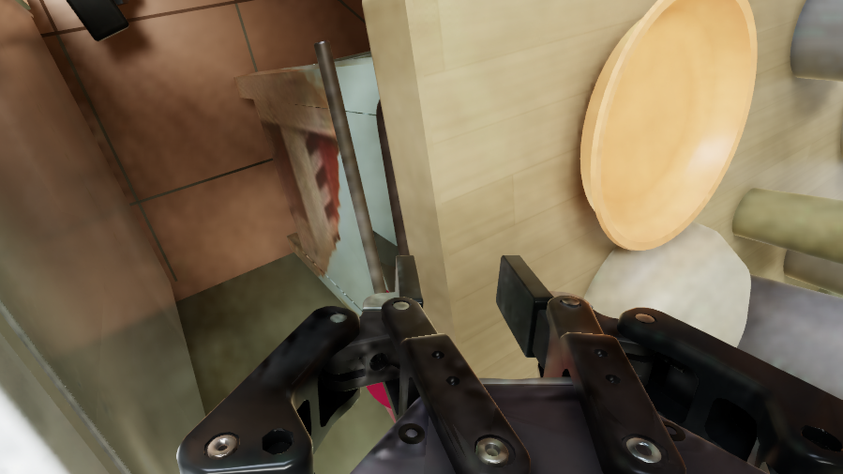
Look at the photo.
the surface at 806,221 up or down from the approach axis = down
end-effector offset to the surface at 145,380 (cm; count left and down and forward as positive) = [+23.5, +17.8, +15.9]
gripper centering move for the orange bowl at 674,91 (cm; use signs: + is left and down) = [-19.7, -6.1]
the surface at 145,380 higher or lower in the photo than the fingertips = lower
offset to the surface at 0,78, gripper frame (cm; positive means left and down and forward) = [+35.5, -7.0, +25.3]
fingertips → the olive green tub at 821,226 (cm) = 44.0
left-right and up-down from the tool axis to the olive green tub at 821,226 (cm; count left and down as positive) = [-37.9, +5.6]
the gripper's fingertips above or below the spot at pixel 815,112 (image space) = below
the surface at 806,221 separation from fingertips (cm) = 44.1
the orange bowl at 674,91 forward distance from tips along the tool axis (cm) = 19.4
